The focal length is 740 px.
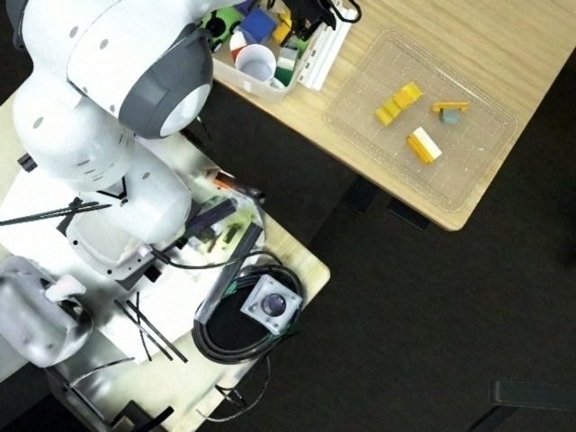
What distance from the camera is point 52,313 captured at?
4.101ft

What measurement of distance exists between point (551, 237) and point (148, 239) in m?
1.578

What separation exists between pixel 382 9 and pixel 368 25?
42mm

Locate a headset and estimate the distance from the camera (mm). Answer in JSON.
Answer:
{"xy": [55, 319], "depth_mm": 1245}

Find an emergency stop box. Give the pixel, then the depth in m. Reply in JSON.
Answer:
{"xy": [266, 305], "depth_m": 1.253}

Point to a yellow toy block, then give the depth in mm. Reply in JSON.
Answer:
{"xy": [383, 116], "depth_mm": 1401}

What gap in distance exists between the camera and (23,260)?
1.338 m

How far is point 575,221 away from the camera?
2.237 meters

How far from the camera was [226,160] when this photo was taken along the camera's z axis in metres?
2.218

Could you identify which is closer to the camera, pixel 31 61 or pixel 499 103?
pixel 499 103

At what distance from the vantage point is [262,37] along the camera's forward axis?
137.0 centimetres

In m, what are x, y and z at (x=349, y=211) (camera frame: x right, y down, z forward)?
(0.183, -0.012, 2.216)

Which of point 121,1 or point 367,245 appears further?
point 367,245

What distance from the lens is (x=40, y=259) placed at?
54.04 inches

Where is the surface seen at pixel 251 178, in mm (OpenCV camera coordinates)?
(-108, -111, 2215)

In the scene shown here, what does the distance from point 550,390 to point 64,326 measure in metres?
0.768

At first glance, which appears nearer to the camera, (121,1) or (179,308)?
(121,1)

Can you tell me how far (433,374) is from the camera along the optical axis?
2.176m

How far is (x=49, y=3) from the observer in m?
0.670

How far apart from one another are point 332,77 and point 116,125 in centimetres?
71.4
